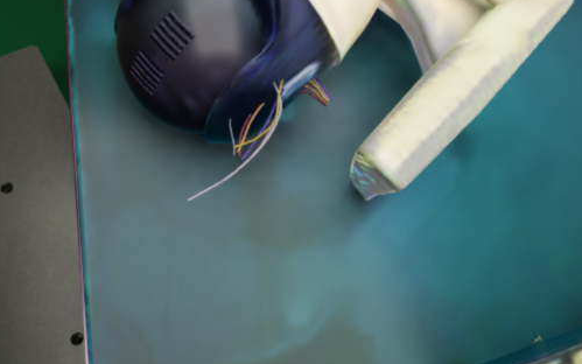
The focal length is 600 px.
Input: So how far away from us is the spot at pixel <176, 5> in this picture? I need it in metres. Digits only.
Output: 0.300
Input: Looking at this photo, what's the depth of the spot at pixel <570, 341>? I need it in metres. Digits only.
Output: 0.307
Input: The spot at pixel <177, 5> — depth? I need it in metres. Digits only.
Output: 0.300
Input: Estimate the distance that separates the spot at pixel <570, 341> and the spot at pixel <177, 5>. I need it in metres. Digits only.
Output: 0.264
